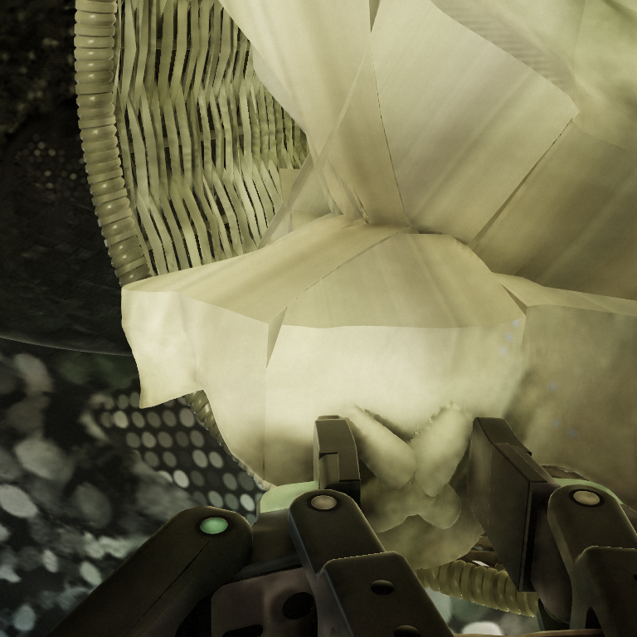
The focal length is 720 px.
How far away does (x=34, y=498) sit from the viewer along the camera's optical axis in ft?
2.437

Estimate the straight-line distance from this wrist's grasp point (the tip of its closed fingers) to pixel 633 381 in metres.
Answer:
0.062

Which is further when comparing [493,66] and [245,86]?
[245,86]

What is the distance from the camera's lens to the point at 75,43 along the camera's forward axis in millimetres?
229

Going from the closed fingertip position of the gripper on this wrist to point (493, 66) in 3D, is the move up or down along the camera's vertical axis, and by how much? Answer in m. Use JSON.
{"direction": "up", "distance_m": 0.096}

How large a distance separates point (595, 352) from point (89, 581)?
66.6cm

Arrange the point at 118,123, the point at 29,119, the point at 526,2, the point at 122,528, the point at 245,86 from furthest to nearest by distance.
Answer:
1. the point at 122,528
2. the point at 29,119
3. the point at 245,86
4. the point at 118,123
5. the point at 526,2

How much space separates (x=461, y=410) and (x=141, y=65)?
16.4 centimetres

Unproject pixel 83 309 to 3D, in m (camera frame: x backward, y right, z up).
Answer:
(-0.521, -0.170, 0.006)

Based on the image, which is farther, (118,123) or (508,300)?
(118,123)

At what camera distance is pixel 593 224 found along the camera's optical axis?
0.698 feet

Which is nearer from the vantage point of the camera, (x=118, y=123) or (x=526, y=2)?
(x=526, y=2)

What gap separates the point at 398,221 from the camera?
22.2 cm

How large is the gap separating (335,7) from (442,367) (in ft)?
0.307

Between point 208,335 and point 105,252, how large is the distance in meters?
0.335

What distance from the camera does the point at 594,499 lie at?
123 millimetres

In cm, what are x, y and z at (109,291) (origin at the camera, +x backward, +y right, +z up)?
(-50.9, -14.8, 1.9)

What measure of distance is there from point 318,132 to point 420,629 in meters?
0.153

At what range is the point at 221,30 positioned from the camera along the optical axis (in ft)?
0.888

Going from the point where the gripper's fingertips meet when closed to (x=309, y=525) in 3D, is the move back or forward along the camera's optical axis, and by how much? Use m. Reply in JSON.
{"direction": "back", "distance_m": 0.055}

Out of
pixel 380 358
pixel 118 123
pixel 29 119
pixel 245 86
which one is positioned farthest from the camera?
pixel 29 119

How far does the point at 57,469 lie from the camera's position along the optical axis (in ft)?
2.341

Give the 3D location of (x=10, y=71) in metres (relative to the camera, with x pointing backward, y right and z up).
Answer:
(-0.409, -0.175, 0.140)

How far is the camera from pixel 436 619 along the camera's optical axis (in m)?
0.086

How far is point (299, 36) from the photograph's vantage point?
0.189 meters

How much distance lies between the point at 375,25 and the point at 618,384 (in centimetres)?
10.9

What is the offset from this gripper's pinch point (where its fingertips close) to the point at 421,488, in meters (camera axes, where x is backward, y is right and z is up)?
(0.016, 0.001, -0.004)
